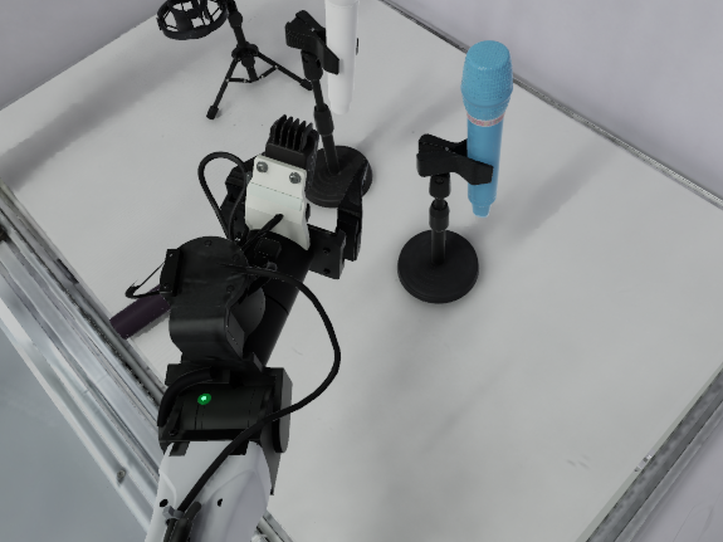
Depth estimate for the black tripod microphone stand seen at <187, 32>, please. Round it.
31 inches
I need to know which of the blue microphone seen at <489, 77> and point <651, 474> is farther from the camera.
point <651, 474>
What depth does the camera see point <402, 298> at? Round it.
32 inches
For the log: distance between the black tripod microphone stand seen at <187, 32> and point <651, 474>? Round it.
31 inches
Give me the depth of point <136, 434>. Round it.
30 inches
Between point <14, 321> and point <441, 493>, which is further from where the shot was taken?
point <14, 321>
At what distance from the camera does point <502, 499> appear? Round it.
27 inches
